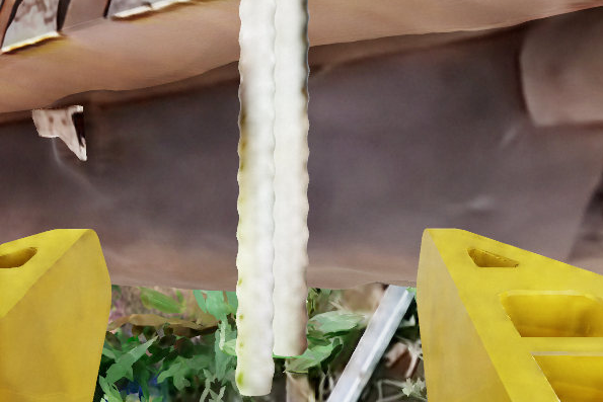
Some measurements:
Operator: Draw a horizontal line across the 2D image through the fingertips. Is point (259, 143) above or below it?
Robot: above
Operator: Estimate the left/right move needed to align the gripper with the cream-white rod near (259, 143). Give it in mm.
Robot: 5 millimeters to the left
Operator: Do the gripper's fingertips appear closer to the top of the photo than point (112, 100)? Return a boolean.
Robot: false
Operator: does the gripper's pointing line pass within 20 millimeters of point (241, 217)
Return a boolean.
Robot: false
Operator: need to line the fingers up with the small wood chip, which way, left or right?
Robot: left
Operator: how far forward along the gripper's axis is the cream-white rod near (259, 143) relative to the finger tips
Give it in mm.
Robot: 58 millimeters
